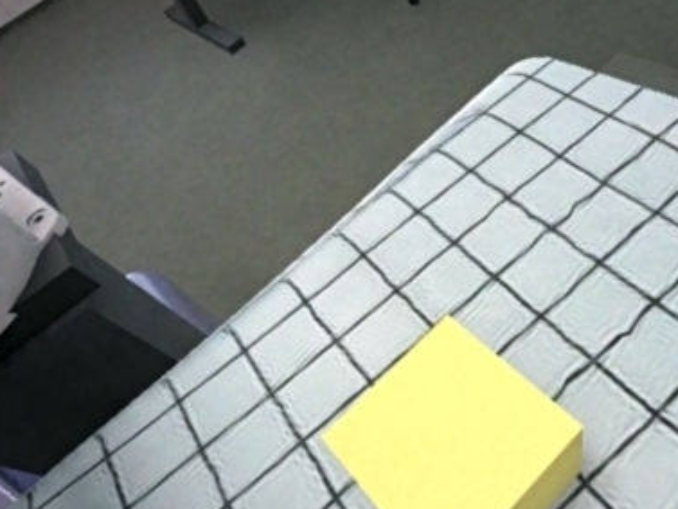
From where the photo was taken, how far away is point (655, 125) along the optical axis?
29.7cm

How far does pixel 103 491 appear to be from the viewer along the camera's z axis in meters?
0.30

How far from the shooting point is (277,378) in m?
0.30

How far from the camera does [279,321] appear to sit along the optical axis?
32.5cm

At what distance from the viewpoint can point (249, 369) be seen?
1.023ft

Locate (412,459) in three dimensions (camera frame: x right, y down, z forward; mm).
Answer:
(28, 74, 172)

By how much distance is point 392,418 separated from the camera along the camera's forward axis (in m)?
0.18

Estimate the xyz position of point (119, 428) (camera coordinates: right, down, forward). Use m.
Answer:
(-0.124, 0.106, 0.323)

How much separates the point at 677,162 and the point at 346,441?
254 millimetres

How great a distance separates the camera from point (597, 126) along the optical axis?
0.32 m

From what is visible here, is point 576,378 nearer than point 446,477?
No

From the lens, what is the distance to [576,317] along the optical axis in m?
0.25

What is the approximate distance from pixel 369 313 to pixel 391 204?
8.5 centimetres

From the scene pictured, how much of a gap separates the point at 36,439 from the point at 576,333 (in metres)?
0.42

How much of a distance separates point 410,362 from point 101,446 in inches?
8.54

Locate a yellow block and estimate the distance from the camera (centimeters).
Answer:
(427,459), 17.0 centimeters

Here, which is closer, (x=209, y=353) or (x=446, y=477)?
(x=446, y=477)
